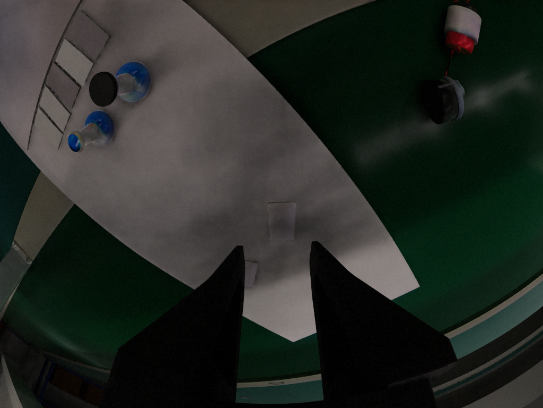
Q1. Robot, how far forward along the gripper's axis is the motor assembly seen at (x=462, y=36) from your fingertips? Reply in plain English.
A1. Projected onto the approach axis, the distance from the fingertips to the motor assembly seen at (x=462, y=36) comes to 11 mm.

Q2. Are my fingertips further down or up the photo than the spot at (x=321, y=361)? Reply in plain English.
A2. In the photo, the fingertips appear further up.

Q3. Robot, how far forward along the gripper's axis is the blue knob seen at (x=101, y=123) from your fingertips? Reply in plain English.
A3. Projected onto the approach axis, the distance from the fingertips to the blue knob seen at (x=101, y=123) comes to 21 mm.

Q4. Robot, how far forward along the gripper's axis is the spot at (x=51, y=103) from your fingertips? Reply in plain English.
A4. Projected onto the approach axis, the distance from the fingertips to the spot at (x=51, y=103) comes to 27 mm.

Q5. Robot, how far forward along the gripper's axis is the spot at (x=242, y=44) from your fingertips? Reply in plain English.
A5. Projected onto the approach axis, the distance from the fingertips to the spot at (x=242, y=44) comes to 28 mm.

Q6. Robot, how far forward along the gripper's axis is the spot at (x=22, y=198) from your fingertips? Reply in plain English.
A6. Projected onto the approach axis, the distance from the fingertips to the spot at (x=22, y=198) comes to 38 mm.

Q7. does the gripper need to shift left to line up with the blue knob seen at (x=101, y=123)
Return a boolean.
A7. true

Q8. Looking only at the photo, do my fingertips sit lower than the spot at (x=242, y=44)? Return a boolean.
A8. True.

